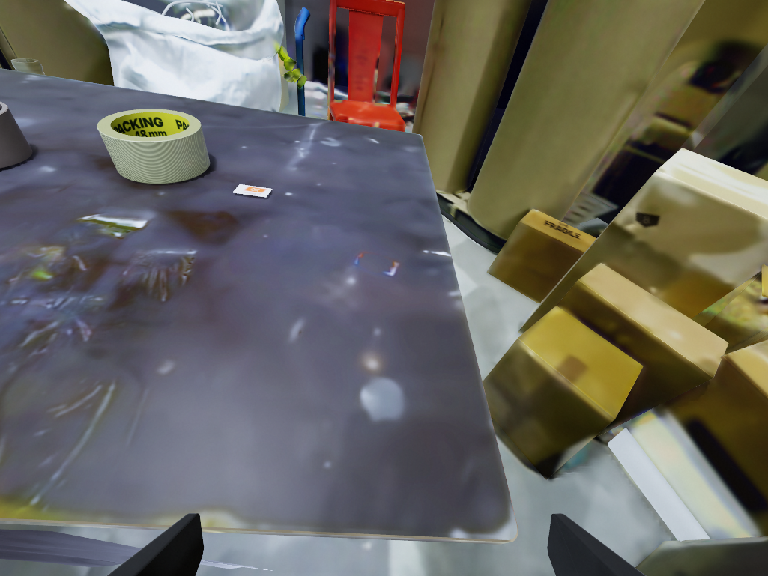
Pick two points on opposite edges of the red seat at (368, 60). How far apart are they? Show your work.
True size ≈ 43.5 cm
Endpoints: (328, 59), (399, 61)
Size in pixels = √((399 - 328)² + (61 - 59)²) = 71 px
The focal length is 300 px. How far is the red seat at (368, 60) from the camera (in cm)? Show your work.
Depth = focal length · true size / size in pixels = 300 · 43.5 / 71 = 183.8 cm
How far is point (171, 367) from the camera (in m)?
0.202
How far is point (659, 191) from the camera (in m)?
0.778
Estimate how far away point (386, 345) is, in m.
0.238
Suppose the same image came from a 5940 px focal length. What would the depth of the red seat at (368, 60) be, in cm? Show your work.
Depth = focal length · true size / size in pixels = 5940 · 43.5 / 71 = 3639.3 cm
